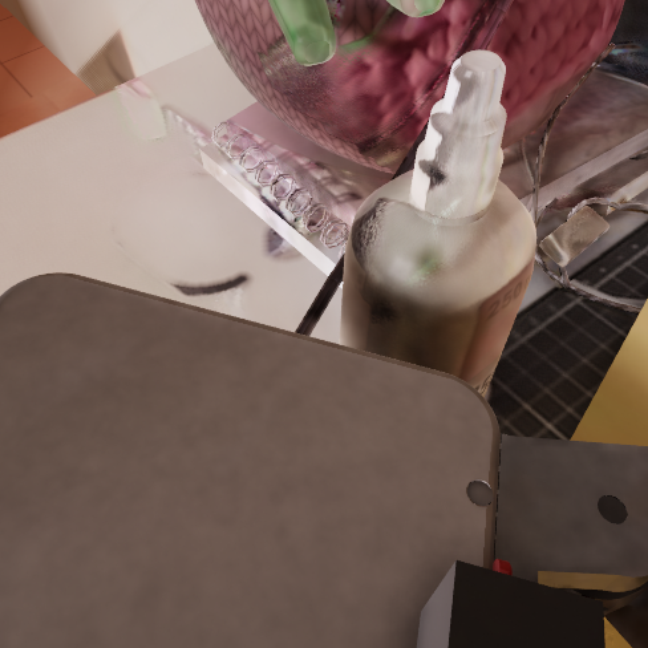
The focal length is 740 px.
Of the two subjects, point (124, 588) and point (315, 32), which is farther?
point (315, 32)

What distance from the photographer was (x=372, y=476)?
0.480 ft

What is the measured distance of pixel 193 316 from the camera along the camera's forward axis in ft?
0.538

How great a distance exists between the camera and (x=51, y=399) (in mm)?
147

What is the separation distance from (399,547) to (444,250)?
0.074m

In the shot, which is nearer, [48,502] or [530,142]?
[48,502]

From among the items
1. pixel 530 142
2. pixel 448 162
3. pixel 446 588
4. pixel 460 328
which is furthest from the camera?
pixel 530 142

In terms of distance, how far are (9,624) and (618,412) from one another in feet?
0.661

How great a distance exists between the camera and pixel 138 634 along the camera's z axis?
0.124 m

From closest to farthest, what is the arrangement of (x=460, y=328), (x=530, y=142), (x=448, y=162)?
(x=448, y=162), (x=460, y=328), (x=530, y=142)

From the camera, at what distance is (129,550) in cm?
13.1

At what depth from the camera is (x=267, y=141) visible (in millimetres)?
335

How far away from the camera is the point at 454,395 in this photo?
0.161 meters

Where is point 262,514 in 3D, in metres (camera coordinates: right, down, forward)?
(-0.011, 0.034, 0.139)

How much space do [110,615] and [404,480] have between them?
58 mm

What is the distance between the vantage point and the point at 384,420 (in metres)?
0.154

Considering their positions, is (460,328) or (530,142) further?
(530,142)

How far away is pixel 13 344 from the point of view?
15.3cm

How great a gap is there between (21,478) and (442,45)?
0.186 meters

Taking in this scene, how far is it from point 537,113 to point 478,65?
14.9 cm

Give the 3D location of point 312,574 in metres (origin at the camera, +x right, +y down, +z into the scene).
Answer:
(-0.002, 0.043, 0.133)

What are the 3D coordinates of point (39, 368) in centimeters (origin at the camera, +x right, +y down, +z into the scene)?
(-5.8, 0.9, 15.1)

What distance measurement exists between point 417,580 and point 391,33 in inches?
6.80
